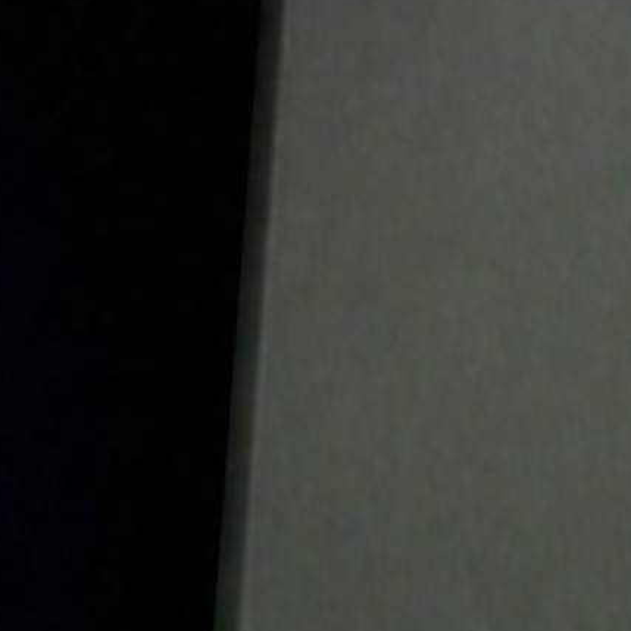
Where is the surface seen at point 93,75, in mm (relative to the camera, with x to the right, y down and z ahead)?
(-55, -59, 741)

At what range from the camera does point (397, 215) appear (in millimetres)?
771

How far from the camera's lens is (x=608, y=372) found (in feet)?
2.652

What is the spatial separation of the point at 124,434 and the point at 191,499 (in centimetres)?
5.9

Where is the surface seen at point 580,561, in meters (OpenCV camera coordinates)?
(0.069, 0.064, 0.767)

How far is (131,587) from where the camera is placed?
2.457 feet

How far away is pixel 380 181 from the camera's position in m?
0.771

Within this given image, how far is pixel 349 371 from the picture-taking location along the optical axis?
2.402ft

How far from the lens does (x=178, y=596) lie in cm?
79.1

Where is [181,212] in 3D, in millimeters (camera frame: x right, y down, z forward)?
(-36, -28, 804)

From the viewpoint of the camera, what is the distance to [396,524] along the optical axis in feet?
2.368

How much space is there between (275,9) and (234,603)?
0.176 meters

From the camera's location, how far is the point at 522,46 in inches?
33.13

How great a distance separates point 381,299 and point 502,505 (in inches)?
2.39

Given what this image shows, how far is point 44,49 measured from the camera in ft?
2.332

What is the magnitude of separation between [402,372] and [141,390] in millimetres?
72
